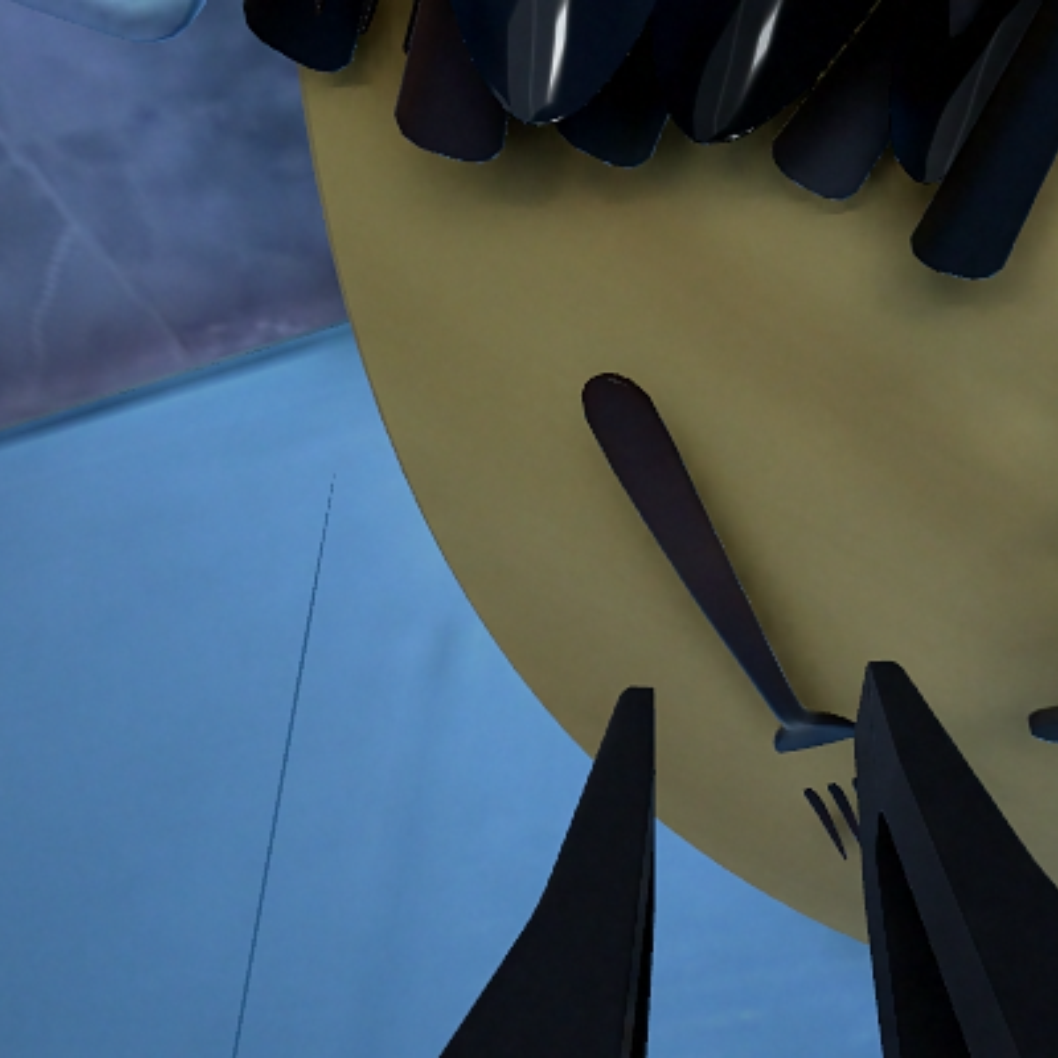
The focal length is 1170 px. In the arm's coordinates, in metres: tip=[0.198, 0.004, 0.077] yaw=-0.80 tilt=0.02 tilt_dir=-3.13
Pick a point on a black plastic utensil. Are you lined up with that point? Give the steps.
Black plastic utensil: at (974, 223)
Where the gripper would land: (738, 313)
Offset right in the picture ≈ 0.029 m
Offset up in the picture ≈ 0.023 m
Picture right, in the arm's axes = (cos(yaw), sin(yaw)) = (cos(-0.80), sin(-0.80)) = (0.697, -0.717)
Picture up, in the arm's axes = (-sin(yaw), cos(yaw)) = (0.717, 0.697)
Move = offset right * picture right + offset up * picture up = 0.029 * (0.697, -0.717) + 0.023 * (0.717, 0.697) = (0.037, -0.005) m
Target = tip + move = (0.198, 0.004) + (0.037, -0.005) = (0.235, -0.001) m
Distance to move = sqrt(0.037^2 + (-0.005)^2) = 0.037 m
Lined up (within 0.02 m)? 0.037 >= 0.02, so no
